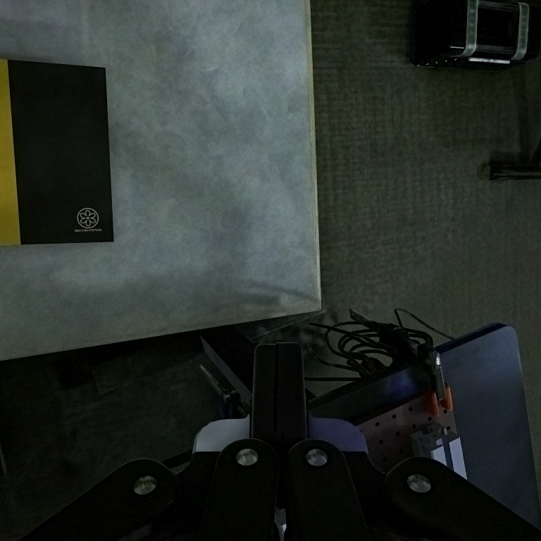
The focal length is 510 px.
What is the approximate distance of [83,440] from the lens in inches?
49.66

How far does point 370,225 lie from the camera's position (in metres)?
1.469

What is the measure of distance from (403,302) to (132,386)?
2.688 ft

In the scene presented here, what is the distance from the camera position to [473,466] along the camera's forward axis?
0.730 m

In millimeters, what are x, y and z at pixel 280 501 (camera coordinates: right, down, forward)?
(2, 51, 113)

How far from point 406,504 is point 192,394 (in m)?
1.312

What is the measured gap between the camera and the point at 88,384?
4.086ft

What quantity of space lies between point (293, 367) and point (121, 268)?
714 mm

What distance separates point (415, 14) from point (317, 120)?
40.6 centimetres

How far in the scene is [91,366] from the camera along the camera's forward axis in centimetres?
117.4

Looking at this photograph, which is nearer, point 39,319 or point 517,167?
point 39,319

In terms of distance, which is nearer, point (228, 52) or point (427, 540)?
point (427, 540)

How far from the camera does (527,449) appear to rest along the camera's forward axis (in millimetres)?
765

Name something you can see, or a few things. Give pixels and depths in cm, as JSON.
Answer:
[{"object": "black rectangular block", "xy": [503, 34], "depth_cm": 139.5}]

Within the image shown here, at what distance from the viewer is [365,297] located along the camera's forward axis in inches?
59.03

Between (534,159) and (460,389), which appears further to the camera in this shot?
(534,159)

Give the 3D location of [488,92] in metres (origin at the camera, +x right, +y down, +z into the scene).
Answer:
(0.661, -0.539, 1.551)

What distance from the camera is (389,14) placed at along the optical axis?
4.570 feet
